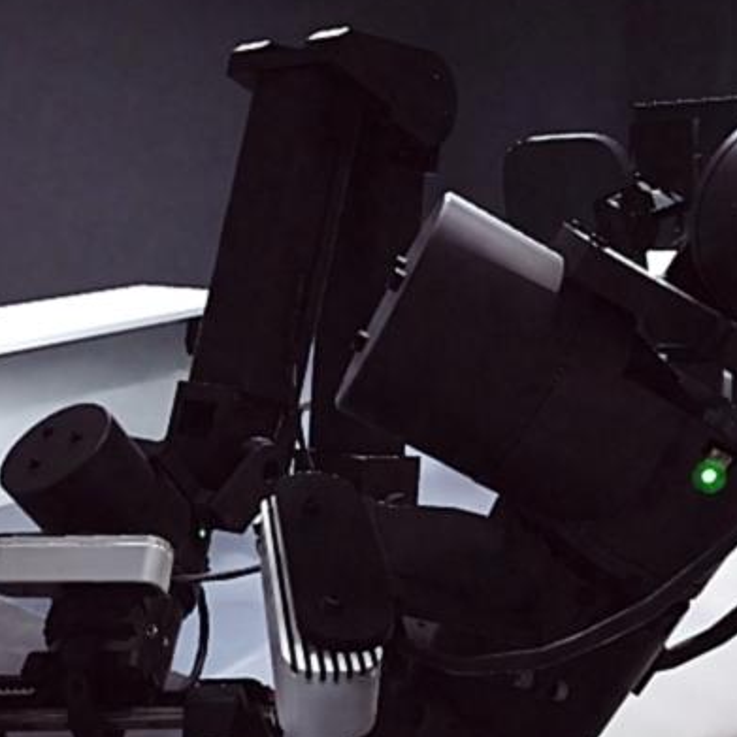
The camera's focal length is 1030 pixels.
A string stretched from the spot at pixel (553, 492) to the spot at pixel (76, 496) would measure 306mm.
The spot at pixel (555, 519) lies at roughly 264mm from the camera.
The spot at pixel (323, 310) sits 673mm from the camera.
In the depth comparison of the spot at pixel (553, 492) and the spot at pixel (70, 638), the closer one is the spot at pixel (553, 492).
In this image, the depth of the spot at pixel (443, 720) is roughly 269mm.
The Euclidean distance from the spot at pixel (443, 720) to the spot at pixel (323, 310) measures 428mm.
